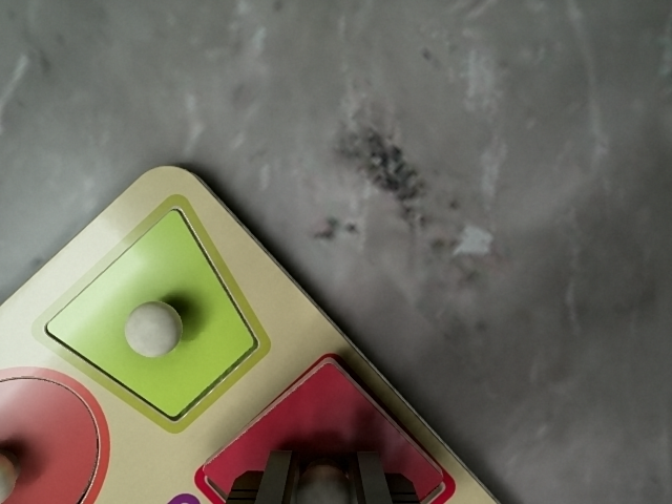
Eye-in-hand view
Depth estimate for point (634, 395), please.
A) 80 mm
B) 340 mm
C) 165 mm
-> C
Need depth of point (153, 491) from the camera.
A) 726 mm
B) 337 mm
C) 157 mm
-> C
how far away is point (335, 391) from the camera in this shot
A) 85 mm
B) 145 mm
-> B
